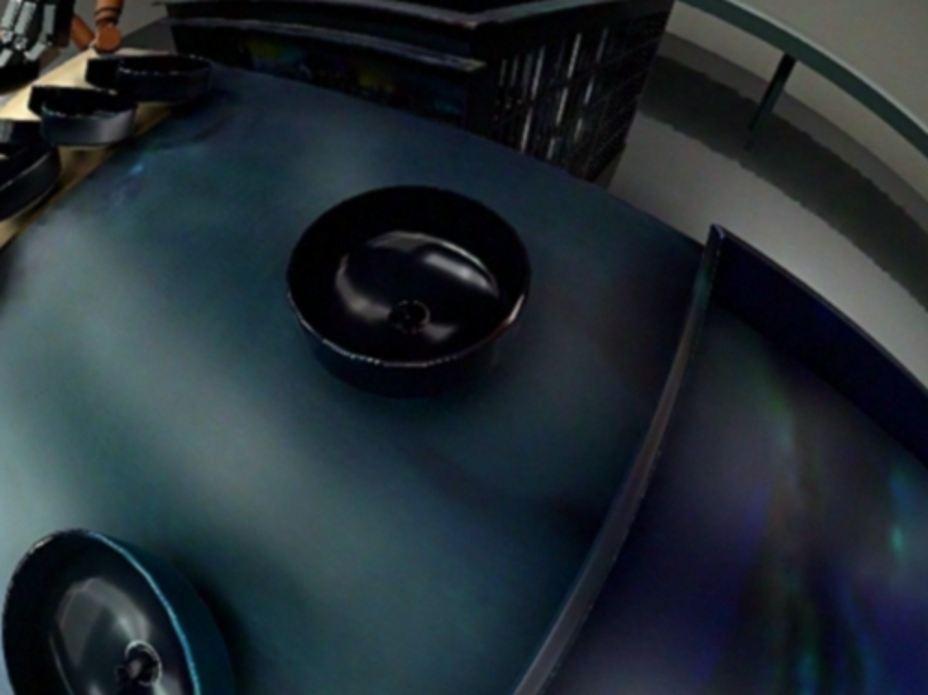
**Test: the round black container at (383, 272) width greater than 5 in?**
no

